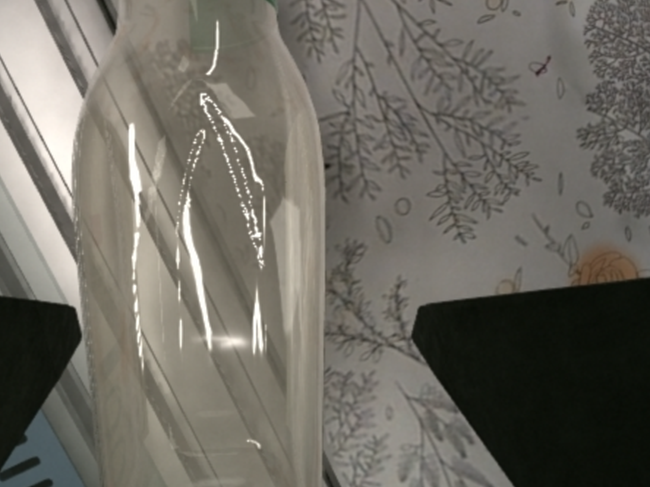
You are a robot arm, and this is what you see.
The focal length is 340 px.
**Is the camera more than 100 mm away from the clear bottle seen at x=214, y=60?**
No

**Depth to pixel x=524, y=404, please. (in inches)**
Depth: 3 in.

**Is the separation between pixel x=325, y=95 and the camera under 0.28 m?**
Yes

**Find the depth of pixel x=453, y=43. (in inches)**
Roughly 5 in from the viewpoint.

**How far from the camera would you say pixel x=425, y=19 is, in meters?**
0.13 m from the camera.

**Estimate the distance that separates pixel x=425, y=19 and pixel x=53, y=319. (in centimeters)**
Somewhere around 16 cm.

